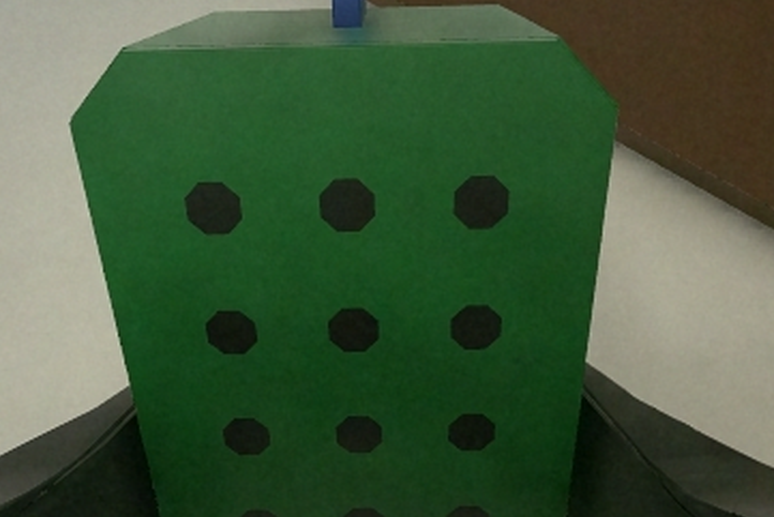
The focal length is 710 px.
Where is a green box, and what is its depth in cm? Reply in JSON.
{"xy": [271, 209], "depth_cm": 9.0}
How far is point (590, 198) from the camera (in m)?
0.089
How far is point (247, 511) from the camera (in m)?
0.114
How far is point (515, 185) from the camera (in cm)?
8.8
